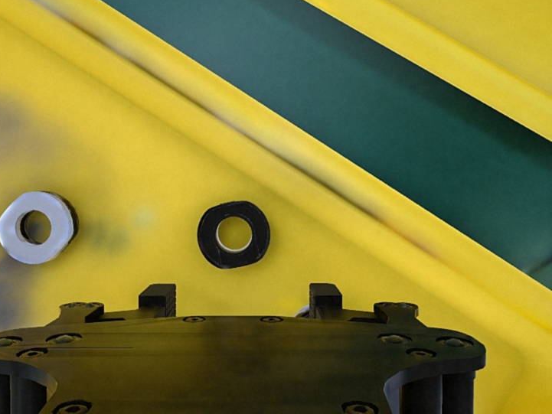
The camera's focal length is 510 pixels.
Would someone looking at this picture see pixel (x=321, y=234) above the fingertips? Yes.
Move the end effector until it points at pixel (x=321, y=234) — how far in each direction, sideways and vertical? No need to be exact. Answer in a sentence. Relative to where the gripper currently aims, pixel (x=321, y=234) lies 3cm right and 2cm up.
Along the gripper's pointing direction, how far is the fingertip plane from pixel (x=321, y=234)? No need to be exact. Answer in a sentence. Pixel (x=321, y=234) lies ahead of the gripper tips, along the gripper axis, by 4cm.
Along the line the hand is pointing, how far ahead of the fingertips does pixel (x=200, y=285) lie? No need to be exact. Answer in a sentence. The forward offset of pixel (x=200, y=285) from the gripper's fingertips along the gripper's pointing direction is 4cm.
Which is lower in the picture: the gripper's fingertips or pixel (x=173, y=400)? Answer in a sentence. In the picture, pixel (x=173, y=400) appears lower than the gripper's fingertips.
